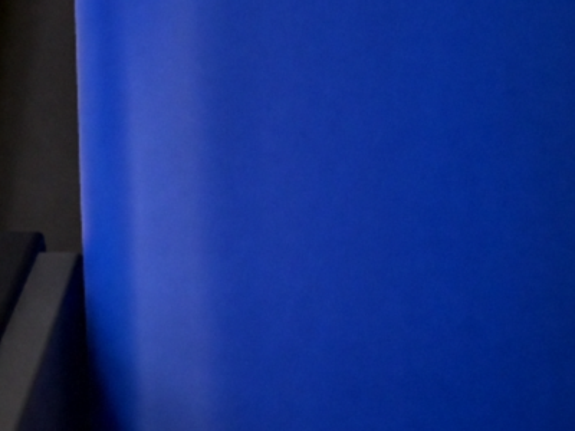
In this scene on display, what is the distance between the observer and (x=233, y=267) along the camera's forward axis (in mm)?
56

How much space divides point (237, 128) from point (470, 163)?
13 mm

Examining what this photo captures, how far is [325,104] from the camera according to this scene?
0.055m

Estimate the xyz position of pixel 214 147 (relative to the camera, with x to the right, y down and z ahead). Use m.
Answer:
(-0.004, -0.004, 0.057)

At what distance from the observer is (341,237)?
55 mm

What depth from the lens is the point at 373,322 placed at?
0.055 meters

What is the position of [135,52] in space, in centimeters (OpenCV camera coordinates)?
(-0.9, -1.0, 5.9)

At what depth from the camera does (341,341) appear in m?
0.055

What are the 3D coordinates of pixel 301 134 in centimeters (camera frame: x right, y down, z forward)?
(0.1, -0.5, 5.6)

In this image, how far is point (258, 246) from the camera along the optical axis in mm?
56

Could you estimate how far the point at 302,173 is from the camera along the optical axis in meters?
0.055

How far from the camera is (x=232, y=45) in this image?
0.056 m

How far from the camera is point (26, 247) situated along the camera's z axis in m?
0.068

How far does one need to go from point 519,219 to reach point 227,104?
18 mm
